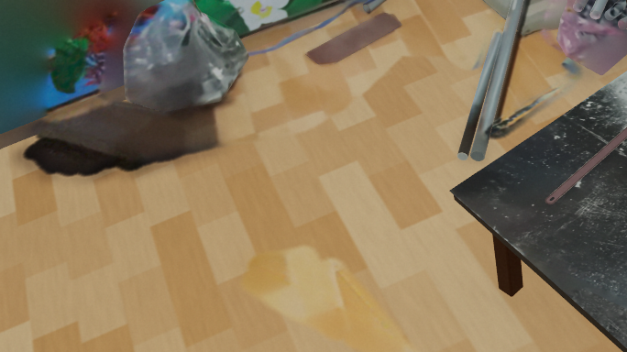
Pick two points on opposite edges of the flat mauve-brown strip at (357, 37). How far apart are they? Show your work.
Actual span ≈ 22.7 cm
Edge pixels: (315, 61), (396, 17)
Apparent span = √((396 - 315)² + (61 - 17)²) = 92 px
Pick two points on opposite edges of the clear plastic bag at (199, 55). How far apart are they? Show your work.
Actual span ≈ 27.7 cm
Edge pixels: (123, 55), (248, 55)
Apparent span = 248 - 123 = 125 px
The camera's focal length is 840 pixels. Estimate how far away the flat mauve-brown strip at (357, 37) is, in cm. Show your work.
Depth = focal length × actual span / apparent span = 840 × 22.7 / 92 = 207.3 cm
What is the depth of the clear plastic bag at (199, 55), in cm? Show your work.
Depth = focal length × actual span / apparent span = 840 × 27.7 / 125 = 186.1 cm
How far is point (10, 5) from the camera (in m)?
1.779
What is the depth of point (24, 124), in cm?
196.0
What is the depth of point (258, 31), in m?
2.032
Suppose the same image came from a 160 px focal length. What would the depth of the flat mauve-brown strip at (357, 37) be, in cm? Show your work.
Depth = focal length × actual span / apparent span = 160 × 22.7 / 92 = 39.5 cm
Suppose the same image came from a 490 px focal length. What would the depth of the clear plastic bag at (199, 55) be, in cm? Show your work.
Depth = focal length × actual span / apparent span = 490 × 27.7 / 125 = 108.6 cm
